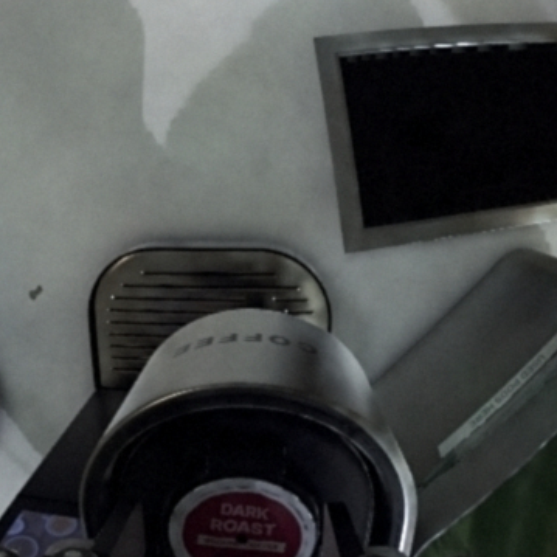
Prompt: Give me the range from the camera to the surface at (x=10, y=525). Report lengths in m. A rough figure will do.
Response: roughly 0.24 m

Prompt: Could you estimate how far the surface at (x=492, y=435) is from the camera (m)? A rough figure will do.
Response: roughly 0.29 m

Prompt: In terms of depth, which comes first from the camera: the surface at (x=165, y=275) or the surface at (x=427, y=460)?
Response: the surface at (x=427, y=460)

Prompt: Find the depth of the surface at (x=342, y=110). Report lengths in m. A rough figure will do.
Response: roughly 0.42 m

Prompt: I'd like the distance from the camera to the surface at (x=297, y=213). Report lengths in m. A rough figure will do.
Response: roughly 0.44 m

